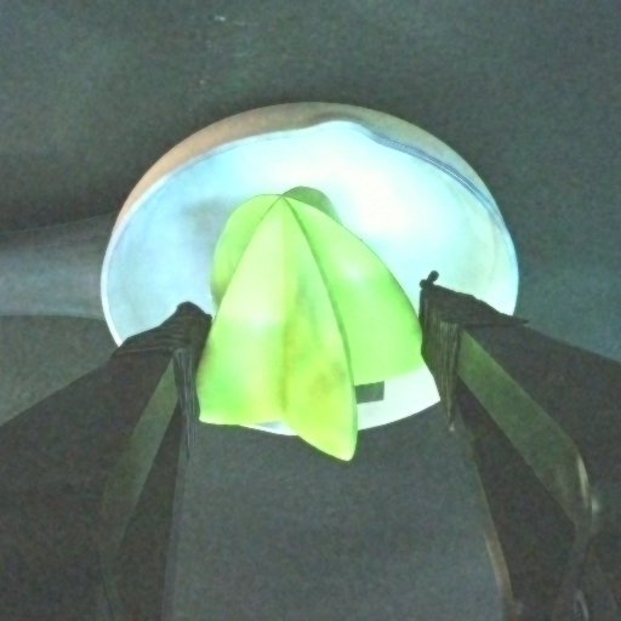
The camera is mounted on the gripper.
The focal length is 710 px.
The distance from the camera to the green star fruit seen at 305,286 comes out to 11.9 cm.
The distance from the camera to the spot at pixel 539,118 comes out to 19.8 cm.
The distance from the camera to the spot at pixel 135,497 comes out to 9.0 cm.
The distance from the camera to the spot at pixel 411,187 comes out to 20.8 cm.
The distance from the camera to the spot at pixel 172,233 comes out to 21.2 cm.
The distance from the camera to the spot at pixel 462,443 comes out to 12.9 cm.
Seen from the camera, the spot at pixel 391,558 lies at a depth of 38.6 cm.
